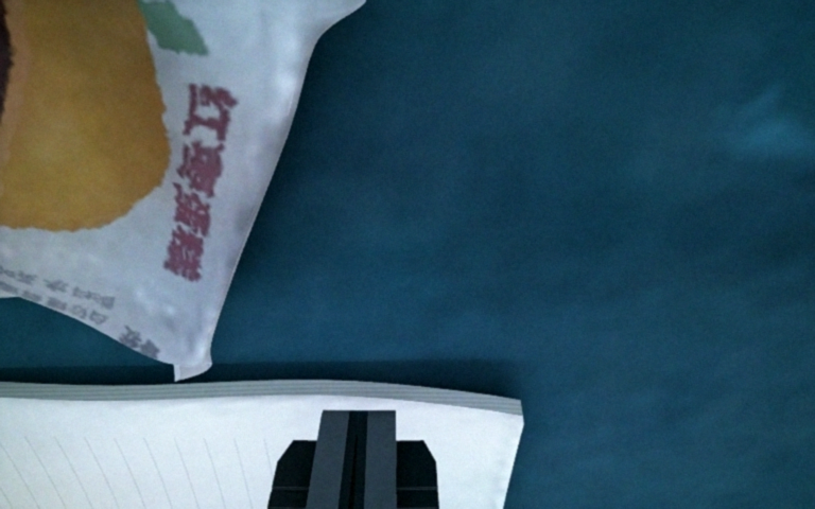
Work out how far the gripper fingertips are from the point at (652, 333). Use millimetres. Just the number.
87

Which is closest to the pincers, the point at (450, 240) or the point at (742, 20)?
point at (450, 240)

